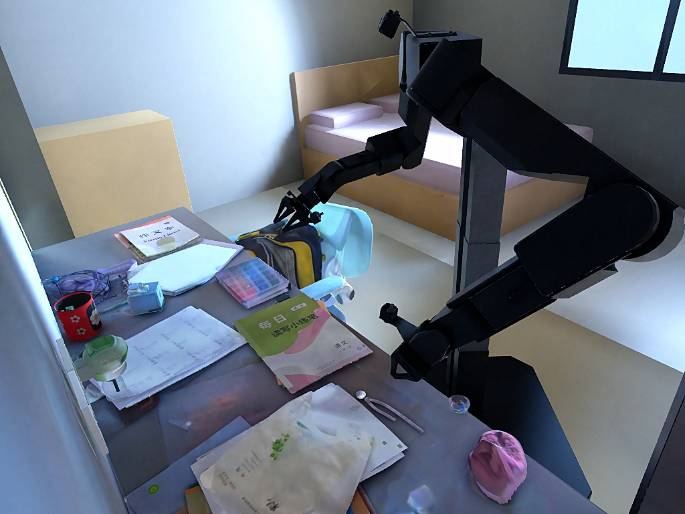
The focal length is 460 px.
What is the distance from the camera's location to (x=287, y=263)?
5.640ft

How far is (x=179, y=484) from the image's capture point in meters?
0.764

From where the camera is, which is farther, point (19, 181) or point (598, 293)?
point (598, 293)

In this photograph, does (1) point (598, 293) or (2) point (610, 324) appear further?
(1) point (598, 293)

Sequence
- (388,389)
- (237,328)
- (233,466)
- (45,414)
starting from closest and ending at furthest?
(45,414) < (233,466) < (388,389) < (237,328)

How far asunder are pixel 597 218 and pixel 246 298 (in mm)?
874

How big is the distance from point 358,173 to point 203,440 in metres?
0.850

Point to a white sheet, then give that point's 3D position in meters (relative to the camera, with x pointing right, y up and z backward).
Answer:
(337, 400), at (-0.010, -0.275, -0.878)

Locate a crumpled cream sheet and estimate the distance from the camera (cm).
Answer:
(289,464), 76.0 cm

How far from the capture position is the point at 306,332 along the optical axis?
107.1 centimetres

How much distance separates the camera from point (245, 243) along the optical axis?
1.795 m

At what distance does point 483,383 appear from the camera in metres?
1.279

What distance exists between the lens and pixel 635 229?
528 mm

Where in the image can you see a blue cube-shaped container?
(151, 293)

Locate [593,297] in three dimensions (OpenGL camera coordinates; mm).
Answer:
(1325, -213, -2417)

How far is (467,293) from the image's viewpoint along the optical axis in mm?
704

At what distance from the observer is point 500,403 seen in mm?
1512

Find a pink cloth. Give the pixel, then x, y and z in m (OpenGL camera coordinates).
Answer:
(492, 458), at (0.236, -0.317, -0.722)

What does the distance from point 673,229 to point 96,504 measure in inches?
25.71

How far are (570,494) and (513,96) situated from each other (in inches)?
24.10

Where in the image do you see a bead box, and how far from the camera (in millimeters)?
(249, 287), 1253 millimeters

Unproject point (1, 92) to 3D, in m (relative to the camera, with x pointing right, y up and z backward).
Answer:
(-1.189, 0.572, -1.595)
